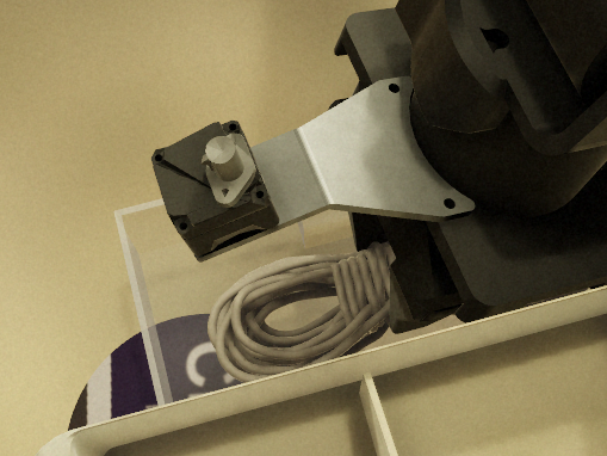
The actual distance between pixel column 506, row 36 and pixel column 154, row 441 is close to 13.1 cm.
The actual distance between pixel column 401, row 166 and pixel column 602, row 158 is close to 5.4 cm.
The actual distance between pixel column 484, row 262 and pixel column 544, row 128 is close to 5.1 cm.
The distance between the camera and pixel column 602, row 158 comes out to 28.6 cm.
Pixel column 154, row 441 appears at a camera distance of 24.2 cm.
The distance from the camera to pixel column 401, row 166 exceeds that to pixel column 544, row 128 by 4.3 cm.
The distance from the camera to pixel column 506, row 36 is 26.8 cm.
The camera is separated from pixel column 465, row 301 by 29.1 cm.
